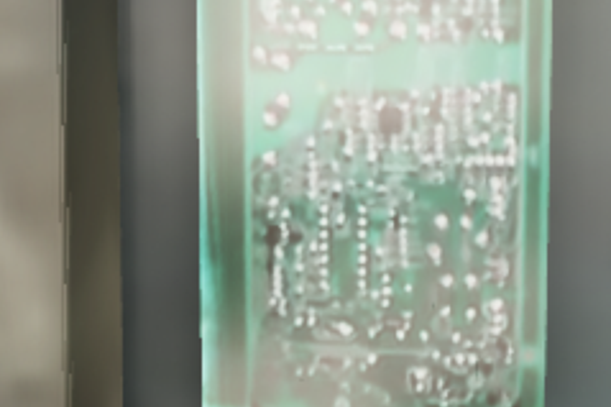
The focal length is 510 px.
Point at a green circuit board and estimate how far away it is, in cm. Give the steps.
Location: (328, 172)
Opposite edges: (200, 175), (549, 175)
Apparent size = 549 - 200 = 349 px
Physical size ~ 8.4 cm
Depth = focal length * physical size / apparent size = 510 * 8.4 / 349 = 12.3 cm
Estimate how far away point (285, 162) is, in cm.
12.1
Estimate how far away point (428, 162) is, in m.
0.12
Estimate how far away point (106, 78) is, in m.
0.13
